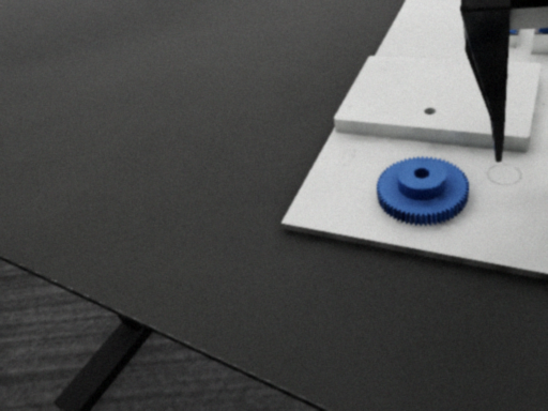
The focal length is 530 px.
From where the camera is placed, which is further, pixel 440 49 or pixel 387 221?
pixel 440 49

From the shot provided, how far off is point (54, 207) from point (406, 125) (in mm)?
308

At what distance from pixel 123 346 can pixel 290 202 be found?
94.5 cm

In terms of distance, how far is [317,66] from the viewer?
0.55 m

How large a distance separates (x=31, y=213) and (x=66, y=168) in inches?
2.38

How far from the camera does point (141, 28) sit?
0.71 meters

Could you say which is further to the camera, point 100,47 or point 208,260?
point 100,47

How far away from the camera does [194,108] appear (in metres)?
0.54

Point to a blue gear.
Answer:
(397, 196)

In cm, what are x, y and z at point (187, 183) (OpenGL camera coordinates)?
(-7.4, 1.9, -45.2)

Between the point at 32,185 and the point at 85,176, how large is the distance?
0.05 meters

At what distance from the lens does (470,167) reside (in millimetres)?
391

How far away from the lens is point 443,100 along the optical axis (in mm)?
434

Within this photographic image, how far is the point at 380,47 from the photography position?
1.782ft

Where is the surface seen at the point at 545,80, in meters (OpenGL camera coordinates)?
(0.231, 0.106, -0.451)

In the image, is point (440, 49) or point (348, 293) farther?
point (440, 49)

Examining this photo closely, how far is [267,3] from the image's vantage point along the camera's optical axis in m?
0.70

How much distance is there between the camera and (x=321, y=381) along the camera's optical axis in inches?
11.79
